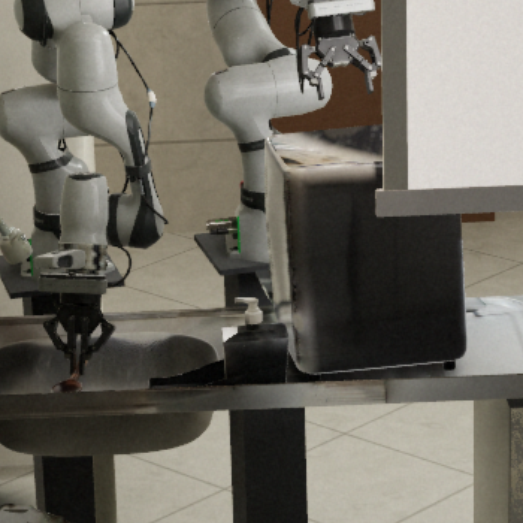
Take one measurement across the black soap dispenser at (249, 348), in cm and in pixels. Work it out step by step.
Actual size ≈ 10.9 cm
Endpoints: (224, 352), (288, 342)
Size in pixels = sqrt((288 - 224)^2 + (352 - 342)^2) = 65 px
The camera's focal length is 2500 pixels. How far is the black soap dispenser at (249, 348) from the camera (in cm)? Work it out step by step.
Depth = focal length * actual size / size in pixels = 2500 * 10.9 / 65 = 419.2 cm
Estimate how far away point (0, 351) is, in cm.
459.1
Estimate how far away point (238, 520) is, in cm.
526.8
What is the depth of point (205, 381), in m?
4.32
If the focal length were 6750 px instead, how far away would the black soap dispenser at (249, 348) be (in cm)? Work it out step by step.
Depth = focal length * actual size / size in pixels = 6750 * 10.9 / 65 = 1131.9 cm
